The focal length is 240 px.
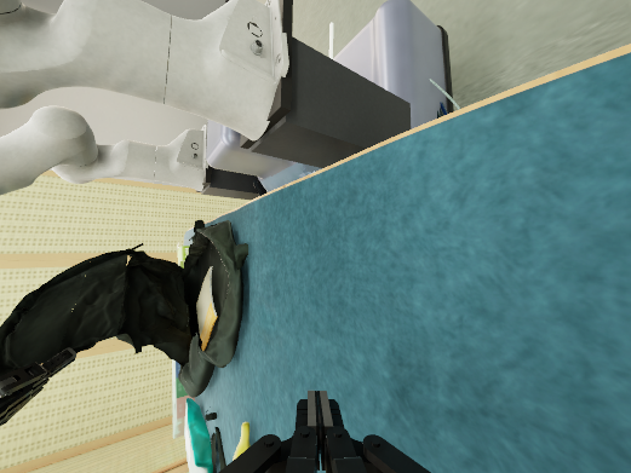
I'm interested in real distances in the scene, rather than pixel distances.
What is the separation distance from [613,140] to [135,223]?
1.732 m

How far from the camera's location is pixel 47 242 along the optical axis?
111.3cm

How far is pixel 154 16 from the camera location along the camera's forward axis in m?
0.250

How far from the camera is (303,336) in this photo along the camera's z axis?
283 mm

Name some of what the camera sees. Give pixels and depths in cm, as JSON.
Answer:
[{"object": "black backpack", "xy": [121, 305], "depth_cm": 50.5}]

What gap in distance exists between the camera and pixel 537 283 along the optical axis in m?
0.123

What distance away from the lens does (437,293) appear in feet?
0.526

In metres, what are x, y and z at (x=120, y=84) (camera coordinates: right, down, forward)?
(-0.242, -0.189, 0.267)

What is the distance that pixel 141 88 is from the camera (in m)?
0.277

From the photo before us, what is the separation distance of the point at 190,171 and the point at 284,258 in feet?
1.871

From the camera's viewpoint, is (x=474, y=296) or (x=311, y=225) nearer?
(x=474, y=296)

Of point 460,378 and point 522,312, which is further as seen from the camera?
point 460,378

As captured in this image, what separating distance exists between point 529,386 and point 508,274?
53mm

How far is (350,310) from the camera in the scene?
0.222 m

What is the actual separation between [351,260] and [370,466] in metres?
0.133

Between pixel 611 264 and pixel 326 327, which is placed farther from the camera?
pixel 326 327

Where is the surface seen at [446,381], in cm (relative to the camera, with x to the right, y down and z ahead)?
(7.8, 8.7, 15.7)

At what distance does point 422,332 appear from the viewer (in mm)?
169
